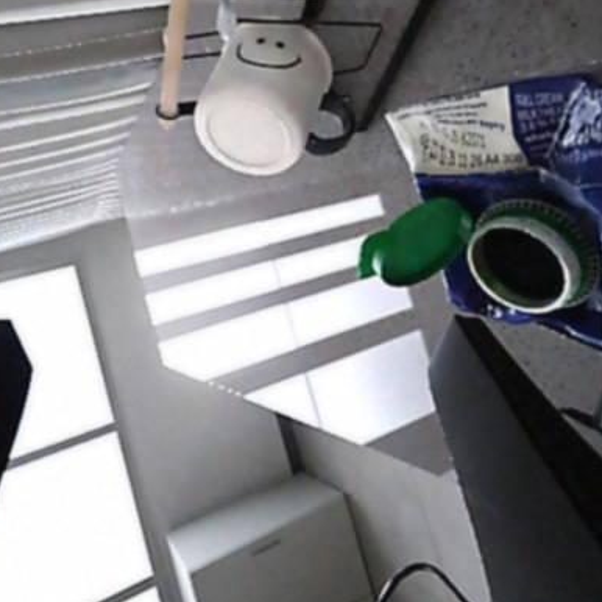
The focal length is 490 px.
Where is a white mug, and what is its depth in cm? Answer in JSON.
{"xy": [267, 75], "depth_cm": 34.3}
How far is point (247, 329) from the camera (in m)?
0.85
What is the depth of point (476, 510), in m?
0.10
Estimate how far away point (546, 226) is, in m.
0.12
